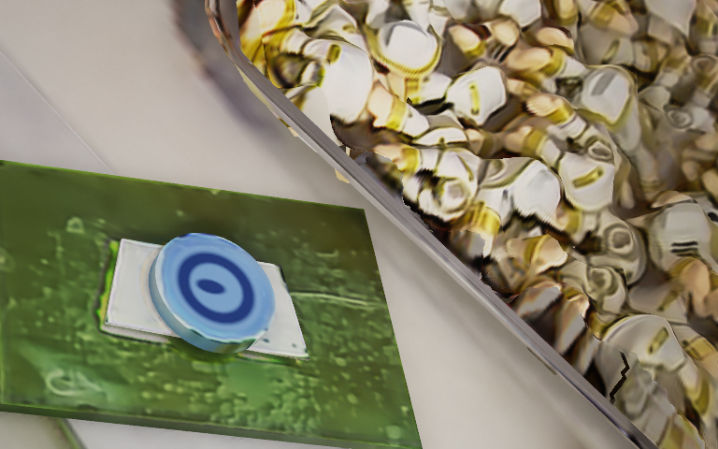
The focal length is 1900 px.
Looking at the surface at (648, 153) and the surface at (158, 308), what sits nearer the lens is the surface at (158, 308).
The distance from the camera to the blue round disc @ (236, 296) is 0.418 meters.
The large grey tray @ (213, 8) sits 0.453 meters from the camera.
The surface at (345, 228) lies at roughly 0.459 meters from the camera.
